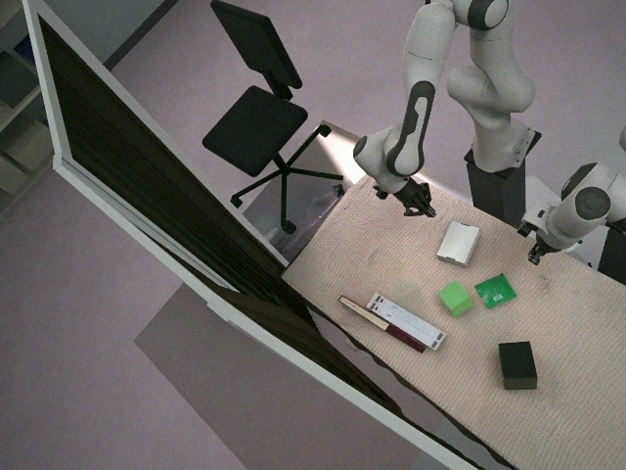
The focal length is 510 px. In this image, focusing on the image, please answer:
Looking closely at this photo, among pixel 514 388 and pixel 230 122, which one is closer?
pixel 514 388

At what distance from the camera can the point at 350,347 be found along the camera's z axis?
238.6cm

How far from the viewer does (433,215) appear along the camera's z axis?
5.241ft

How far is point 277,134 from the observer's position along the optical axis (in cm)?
253.5

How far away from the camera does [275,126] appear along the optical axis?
256.4 cm

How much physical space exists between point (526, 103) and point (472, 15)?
0.359 metres

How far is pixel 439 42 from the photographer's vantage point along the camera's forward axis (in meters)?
1.227

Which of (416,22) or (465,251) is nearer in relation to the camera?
(416,22)

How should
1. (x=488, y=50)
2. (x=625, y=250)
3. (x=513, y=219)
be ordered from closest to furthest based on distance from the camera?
(x=488, y=50) → (x=625, y=250) → (x=513, y=219)

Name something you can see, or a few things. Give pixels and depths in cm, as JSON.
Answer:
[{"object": "black box", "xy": [520, 352], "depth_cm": 137.7}, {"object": "shallow rectangular box", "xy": [458, 254], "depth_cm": 162.9}, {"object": "green cube", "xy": [450, 298], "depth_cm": 154.3}, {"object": "green packet", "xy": [495, 296], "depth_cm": 155.9}, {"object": "long white slab", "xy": [380, 303], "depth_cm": 166.9}]

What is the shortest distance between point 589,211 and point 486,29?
491 millimetres

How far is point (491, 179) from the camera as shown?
178.4 cm

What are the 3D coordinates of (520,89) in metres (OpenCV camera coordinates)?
(0.570, -0.398, 1.412)

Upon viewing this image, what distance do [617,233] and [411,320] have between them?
66.2 cm

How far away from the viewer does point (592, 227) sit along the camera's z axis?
1078 millimetres

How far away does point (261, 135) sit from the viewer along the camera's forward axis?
2.569m

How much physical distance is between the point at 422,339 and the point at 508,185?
653 millimetres

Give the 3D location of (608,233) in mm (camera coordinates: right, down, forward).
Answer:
(893, -4, 1554)
